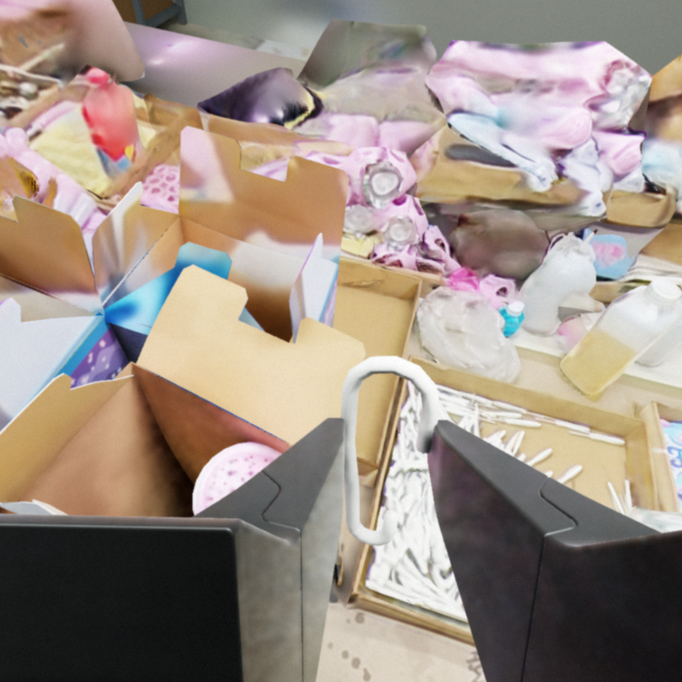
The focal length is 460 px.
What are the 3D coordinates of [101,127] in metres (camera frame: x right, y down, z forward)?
(-0.469, -0.419, 0.897)

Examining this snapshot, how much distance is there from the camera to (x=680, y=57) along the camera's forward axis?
643 mm

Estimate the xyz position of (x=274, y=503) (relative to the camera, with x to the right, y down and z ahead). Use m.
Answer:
(-0.009, 0.022, 0.062)

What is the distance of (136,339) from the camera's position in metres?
0.299

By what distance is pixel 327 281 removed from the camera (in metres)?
0.285

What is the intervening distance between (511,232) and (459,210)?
0.114 m

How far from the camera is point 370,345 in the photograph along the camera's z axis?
0.788 m

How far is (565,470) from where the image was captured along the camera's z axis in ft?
2.216

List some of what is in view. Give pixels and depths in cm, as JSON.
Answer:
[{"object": "white plastic hook", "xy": [430, 419], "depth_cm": 9.8}, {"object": "yellow liquid bottle", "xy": [642, 326], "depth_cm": 63.2}]

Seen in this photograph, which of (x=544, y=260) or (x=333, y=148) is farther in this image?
(x=333, y=148)

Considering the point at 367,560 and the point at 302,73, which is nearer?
the point at 367,560

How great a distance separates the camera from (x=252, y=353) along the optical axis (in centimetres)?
24.1

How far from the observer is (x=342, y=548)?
591mm

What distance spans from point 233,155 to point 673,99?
0.733 m

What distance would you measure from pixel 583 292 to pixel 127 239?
27.55 inches

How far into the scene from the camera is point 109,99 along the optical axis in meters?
0.890

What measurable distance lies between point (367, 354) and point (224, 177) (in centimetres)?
51.2

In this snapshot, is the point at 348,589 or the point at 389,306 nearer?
the point at 348,589
